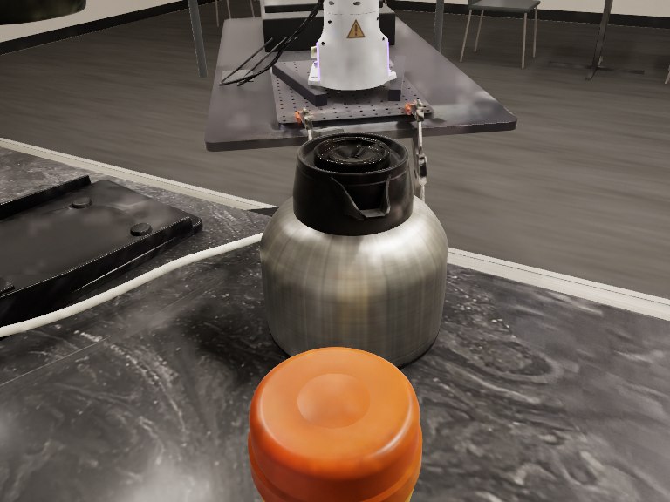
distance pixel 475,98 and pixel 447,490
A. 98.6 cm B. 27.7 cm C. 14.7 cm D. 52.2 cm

A

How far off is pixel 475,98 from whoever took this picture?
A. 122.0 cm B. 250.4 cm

A

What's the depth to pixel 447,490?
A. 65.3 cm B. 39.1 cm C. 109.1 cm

B

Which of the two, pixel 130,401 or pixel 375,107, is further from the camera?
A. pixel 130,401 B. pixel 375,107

B

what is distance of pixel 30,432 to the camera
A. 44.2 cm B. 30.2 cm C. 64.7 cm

A

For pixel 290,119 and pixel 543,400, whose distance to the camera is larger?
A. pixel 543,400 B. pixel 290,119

B

